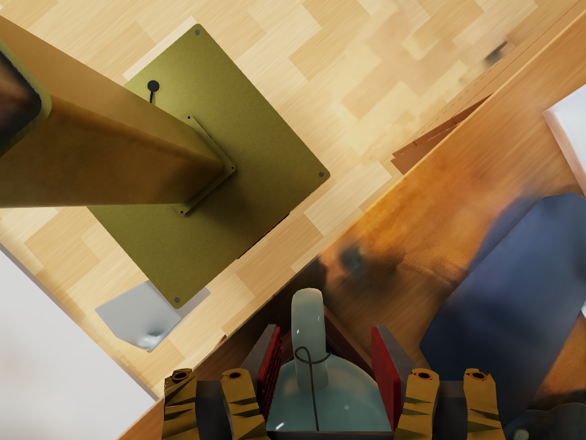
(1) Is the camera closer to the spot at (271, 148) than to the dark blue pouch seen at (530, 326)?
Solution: no
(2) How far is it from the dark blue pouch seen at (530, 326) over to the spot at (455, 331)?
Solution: 7.0 cm
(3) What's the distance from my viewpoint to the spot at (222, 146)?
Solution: 80.5 cm
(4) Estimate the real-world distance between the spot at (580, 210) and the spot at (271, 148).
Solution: 62.6 cm
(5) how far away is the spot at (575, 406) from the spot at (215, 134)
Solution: 77.9 cm
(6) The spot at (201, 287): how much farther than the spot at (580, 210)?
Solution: 54.7 cm
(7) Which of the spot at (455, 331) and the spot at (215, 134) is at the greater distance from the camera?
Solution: the spot at (215, 134)
